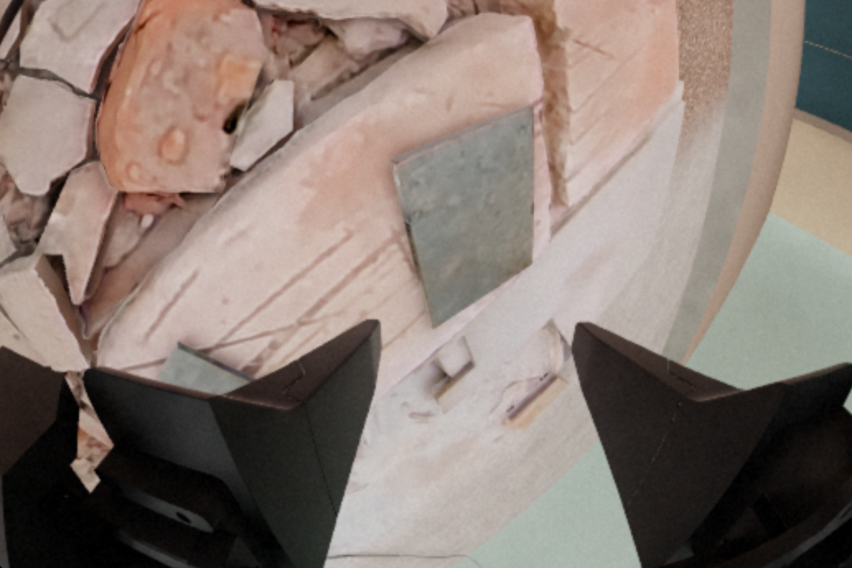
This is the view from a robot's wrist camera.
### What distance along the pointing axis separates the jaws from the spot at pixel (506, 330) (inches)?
Roughly 10.7 in.

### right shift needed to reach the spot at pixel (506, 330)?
Yes.

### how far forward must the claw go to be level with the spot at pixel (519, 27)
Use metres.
Roughly 0.138 m.

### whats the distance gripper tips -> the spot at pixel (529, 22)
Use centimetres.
Roughly 20.3 cm.

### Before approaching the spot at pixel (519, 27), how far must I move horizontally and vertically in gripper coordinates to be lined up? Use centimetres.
Right 3.6 cm, then up 13.2 cm.

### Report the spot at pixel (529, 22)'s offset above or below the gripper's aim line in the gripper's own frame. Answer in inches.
Up 5.4 in.

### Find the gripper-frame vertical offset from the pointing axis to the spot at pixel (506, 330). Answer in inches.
Down 6.0 in.

